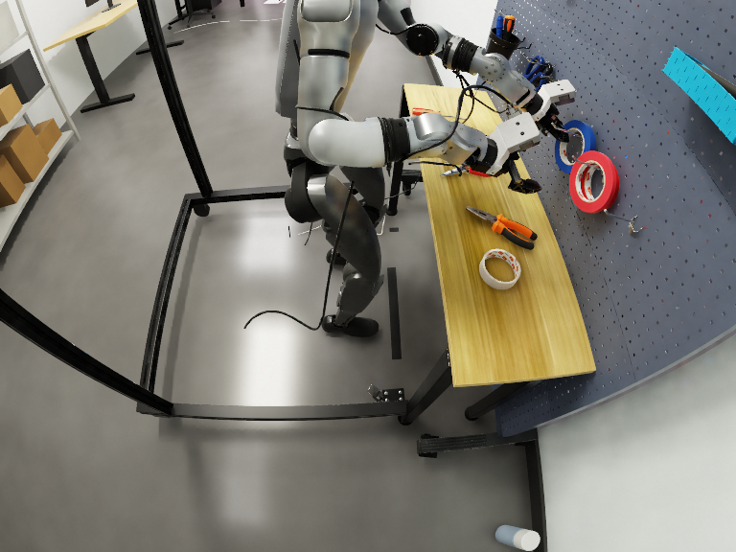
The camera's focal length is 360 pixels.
Q1. Of the bright blue bin @ [716, 103] and the light blue cylinder @ [511, 538], which lies nearer to the camera?
A1. the bright blue bin

Q2. What is the depth value of pixel [380, 497]?
A2. 97.5 cm

Q3. Please tell me the depth of the dark cup holder @ [498, 50] as seen from the camera.
A3. 75.7 cm

Q4. Under 30 cm from the camera, the white tape roll @ [500, 254]?
A4. no

